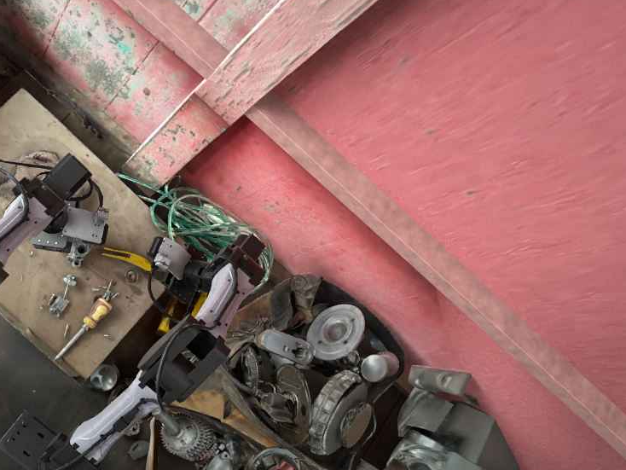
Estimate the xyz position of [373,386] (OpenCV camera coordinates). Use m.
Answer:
(0.127, 0.318, 2.046)

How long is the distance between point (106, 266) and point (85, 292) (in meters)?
0.065

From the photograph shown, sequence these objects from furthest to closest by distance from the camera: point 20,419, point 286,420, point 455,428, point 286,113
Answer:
point 455,428
point 286,420
point 20,419
point 286,113

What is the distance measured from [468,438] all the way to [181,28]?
1109 mm

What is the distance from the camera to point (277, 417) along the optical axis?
6.159ft

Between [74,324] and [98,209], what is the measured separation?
28.2cm

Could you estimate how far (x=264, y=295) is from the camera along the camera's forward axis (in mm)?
2078

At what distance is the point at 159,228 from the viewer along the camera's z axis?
1.956m

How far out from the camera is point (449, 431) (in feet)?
6.881

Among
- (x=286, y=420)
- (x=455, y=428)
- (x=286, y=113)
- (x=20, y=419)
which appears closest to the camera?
(x=286, y=113)

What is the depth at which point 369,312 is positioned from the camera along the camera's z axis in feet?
6.652

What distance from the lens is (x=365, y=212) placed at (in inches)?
62.57

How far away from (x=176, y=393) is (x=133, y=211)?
51.4 cm

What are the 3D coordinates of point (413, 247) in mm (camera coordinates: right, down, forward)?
(164, 21, 1599)

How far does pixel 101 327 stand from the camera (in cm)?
188.7

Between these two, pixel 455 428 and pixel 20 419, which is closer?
pixel 20 419

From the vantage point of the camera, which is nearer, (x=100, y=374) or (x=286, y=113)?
(x=286, y=113)

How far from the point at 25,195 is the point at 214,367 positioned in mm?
402

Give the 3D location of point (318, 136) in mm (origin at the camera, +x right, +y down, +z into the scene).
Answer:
(9, -159, 1562)

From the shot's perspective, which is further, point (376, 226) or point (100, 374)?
point (100, 374)

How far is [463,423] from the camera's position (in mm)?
2101

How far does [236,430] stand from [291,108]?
70.2cm

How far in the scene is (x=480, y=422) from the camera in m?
2.108
